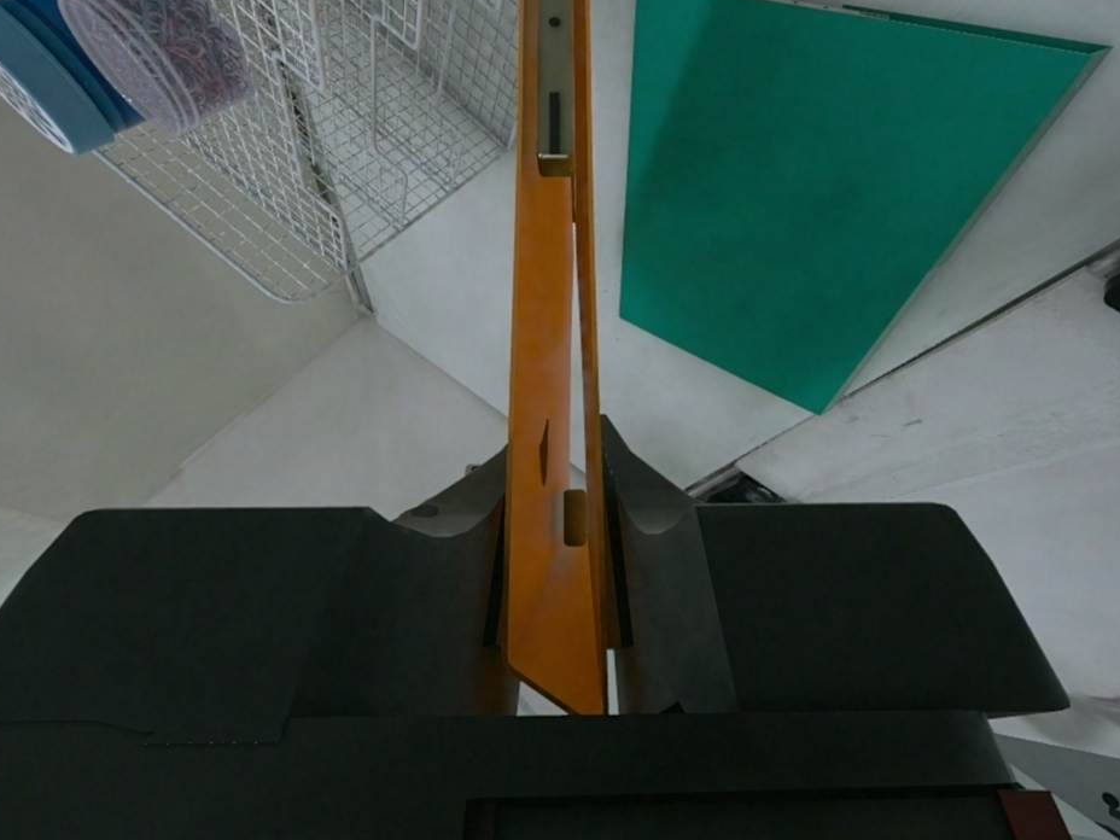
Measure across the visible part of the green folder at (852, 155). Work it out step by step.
Real span: about 31.4 cm
Endpoints: (813, 413), (875, 8)
Span in the image = sqrt((875 - 813)^2 + (413 - 8)^2) = 410 px
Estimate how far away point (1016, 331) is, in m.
0.318
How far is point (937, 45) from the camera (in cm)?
23.2
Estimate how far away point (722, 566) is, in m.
0.030
